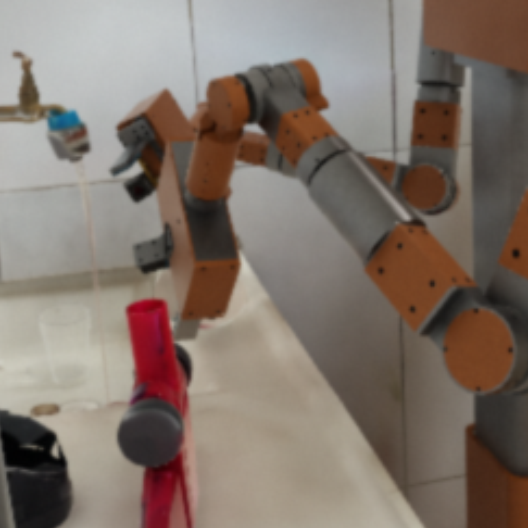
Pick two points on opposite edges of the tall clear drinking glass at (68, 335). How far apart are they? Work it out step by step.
Real size ≈ 11.1 cm
Edges: (60, 304), (80, 381)
Apparent size = √((80 − 60)² + (381 − 304)²) = 80 px
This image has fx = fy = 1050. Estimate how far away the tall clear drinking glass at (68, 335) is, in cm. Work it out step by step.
Distance = focal length × real size ÷ apparent size = 1050 × 11.1 ÷ 80 = 145.7 cm
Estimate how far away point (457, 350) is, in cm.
75.4
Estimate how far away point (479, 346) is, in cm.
74.2
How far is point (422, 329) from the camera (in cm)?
76.0
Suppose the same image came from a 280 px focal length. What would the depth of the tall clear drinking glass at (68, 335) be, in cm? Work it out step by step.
Distance = focal length × real size ÷ apparent size = 280 × 11.1 ÷ 80 = 38.9 cm
